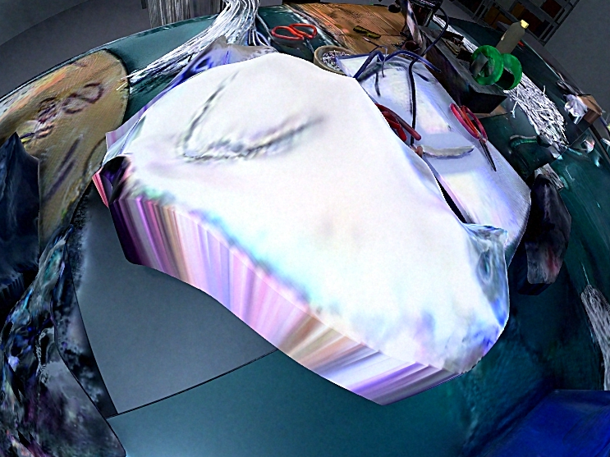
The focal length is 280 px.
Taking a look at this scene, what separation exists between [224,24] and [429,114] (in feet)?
1.390

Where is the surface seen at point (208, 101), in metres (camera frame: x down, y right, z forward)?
(-0.115, -0.087, 0.229)

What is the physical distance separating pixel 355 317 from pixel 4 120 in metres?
0.648

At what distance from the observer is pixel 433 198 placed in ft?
0.661

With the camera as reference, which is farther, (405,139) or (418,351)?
(405,139)

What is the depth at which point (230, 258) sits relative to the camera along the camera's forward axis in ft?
0.525

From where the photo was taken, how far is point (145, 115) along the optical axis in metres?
0.233

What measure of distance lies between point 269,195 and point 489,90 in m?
0.518

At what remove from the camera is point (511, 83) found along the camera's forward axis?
1.286ft

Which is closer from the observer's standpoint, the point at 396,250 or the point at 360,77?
the point at 396,250

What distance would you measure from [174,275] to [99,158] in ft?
0.712

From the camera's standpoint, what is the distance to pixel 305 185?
0.181 meters

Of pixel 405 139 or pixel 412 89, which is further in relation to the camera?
pixel 412 89

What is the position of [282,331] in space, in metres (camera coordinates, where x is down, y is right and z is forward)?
(0.072, -0.015, 0.188)

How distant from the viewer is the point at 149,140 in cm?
22.0

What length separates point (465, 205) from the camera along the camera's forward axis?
0.289m

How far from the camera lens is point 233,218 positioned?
16.4cm
